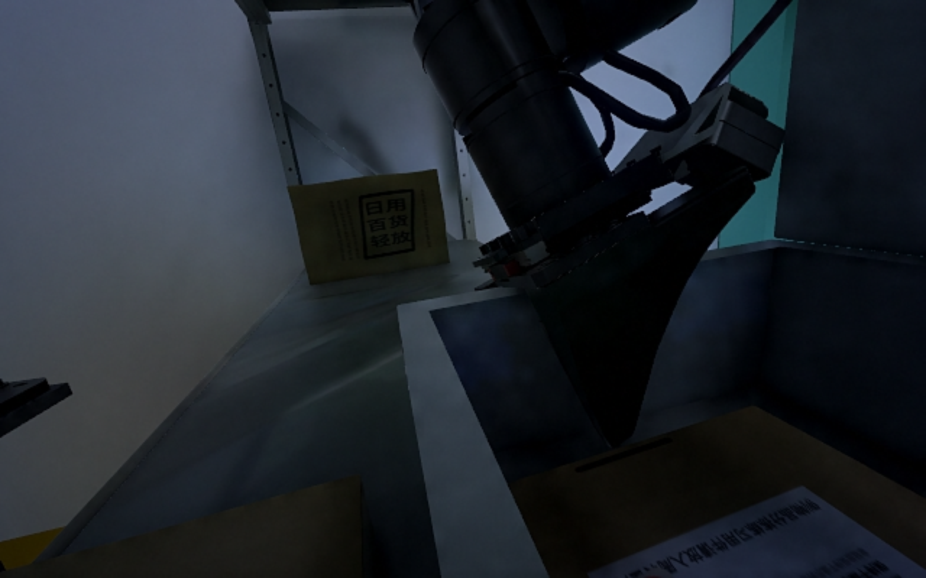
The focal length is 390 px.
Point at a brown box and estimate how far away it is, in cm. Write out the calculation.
Position in the image: (363, 230)
Edges: (298, 236), (443, 212)
Size in the image = sqrt((443 - 298)^2 + (236 - 212)^2) = 147 px
Actual size ≈ 24.5 cm
Distance = focal length * actual size / size in the image = 390 * 24.5 / 147 = 65.0 cm
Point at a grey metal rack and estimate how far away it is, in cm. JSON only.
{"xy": [261, 18], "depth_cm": 74.7}
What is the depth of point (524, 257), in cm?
15.5
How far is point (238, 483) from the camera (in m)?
0.21
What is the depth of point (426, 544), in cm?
15.8
